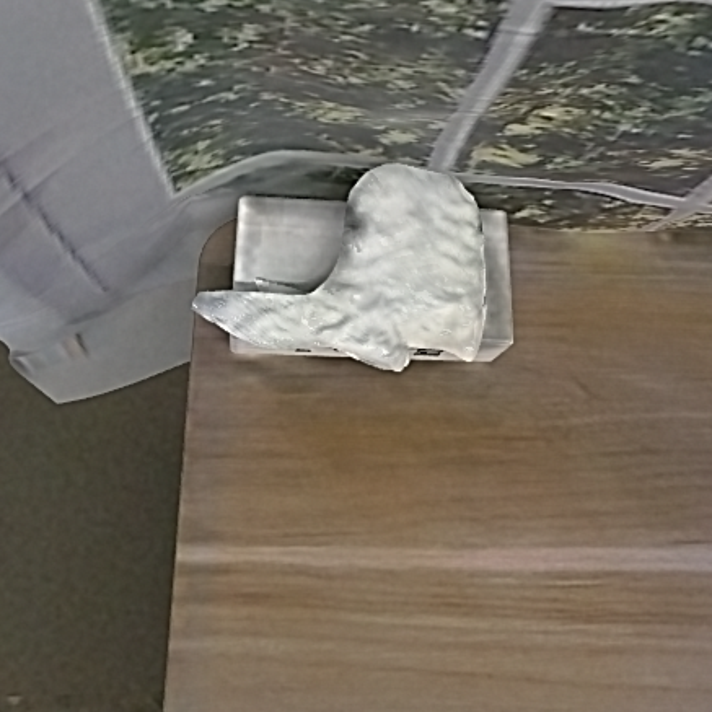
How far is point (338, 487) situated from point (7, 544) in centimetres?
93.2

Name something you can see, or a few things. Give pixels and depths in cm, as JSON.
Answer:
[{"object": "crumpled white cloth", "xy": [430, 269], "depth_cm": 45.1}]

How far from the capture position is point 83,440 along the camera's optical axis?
1.336m

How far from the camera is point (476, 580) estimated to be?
0.499m

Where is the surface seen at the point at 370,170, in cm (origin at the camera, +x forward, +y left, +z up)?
(45.4, -0.7, 9.1)

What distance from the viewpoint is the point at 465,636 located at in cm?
49.4

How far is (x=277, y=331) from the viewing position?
439mm

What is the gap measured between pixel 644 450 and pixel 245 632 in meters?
0.224

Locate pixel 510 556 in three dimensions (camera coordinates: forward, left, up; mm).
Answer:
(504, -78, -96)

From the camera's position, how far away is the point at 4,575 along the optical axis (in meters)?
1.297

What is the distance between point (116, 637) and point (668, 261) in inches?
38.72

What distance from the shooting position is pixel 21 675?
1282 millimetres

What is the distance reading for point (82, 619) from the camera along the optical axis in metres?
1.300

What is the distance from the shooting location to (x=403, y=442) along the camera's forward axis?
0.507 meters

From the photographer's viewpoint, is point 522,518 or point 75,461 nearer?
point 522,518

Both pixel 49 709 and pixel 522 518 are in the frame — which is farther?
pixel 49 709

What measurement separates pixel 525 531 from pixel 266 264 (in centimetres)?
19.0
